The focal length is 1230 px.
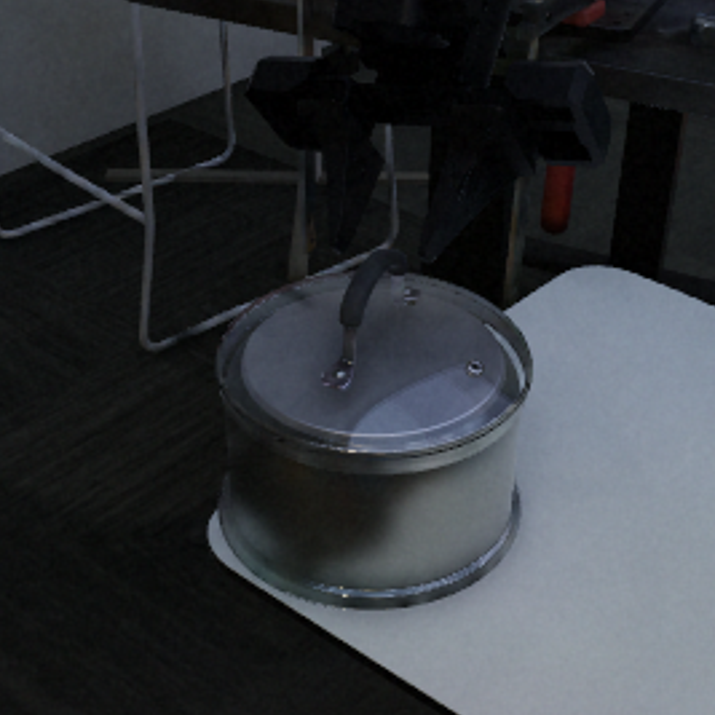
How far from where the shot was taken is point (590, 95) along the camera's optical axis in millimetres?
580

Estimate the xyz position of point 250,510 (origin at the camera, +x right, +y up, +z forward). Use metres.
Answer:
(-0.056, -0.080, 0.646)

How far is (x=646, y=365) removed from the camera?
0.82 metres

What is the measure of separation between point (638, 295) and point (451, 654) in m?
0.38

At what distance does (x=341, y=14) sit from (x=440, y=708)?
13.11 inches

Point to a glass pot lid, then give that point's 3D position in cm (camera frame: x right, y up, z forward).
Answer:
(338, 386), at (-0.9, -1.5, 60.1)

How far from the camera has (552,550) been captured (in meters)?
0.67

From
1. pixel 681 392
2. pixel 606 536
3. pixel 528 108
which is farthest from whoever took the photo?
pixel 681 392

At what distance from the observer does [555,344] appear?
2.755 ft

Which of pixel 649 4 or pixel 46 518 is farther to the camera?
pixel 46 518

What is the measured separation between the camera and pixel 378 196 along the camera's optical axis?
2385mm

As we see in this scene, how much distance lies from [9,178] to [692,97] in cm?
180.7

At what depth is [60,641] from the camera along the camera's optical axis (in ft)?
4.69

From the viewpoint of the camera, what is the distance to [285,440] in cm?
59.1

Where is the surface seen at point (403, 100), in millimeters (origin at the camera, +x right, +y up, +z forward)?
(24, 137, 657)

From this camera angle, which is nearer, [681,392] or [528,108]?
[528,108]

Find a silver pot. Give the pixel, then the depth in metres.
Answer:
(461, 512), 0.622 metres

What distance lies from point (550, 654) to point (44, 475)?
1.19m

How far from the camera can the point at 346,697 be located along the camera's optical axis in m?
1.37
